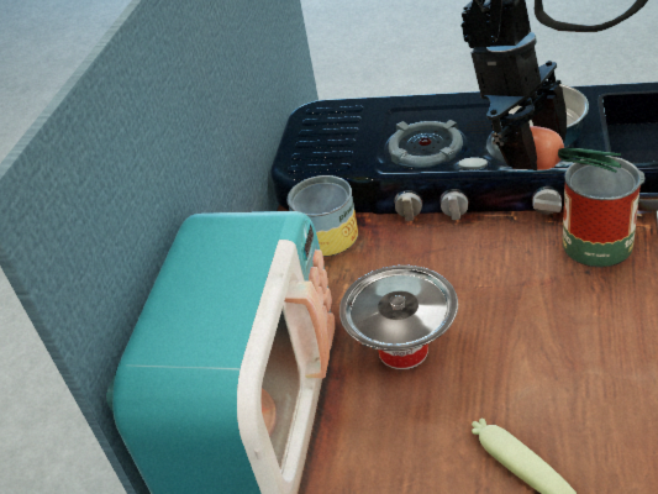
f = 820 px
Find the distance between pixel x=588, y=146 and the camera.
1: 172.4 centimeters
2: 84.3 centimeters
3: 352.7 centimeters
2: 84.3 centimeters
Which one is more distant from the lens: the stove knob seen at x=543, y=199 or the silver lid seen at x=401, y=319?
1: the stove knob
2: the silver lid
1: the stove knob
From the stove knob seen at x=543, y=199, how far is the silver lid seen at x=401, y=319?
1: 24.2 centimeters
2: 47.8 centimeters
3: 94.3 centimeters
1: 24.2 centimeters
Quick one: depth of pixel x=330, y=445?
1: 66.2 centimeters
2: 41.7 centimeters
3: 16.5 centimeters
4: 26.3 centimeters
1: 66.2 centimeters
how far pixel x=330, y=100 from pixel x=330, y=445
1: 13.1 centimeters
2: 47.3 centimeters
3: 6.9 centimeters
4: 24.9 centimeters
2: 47.3 centimeters
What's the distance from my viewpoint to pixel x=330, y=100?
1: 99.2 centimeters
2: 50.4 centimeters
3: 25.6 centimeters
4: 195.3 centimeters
1: 99.2 centimeters
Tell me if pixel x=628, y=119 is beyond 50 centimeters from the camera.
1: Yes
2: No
1: Yes
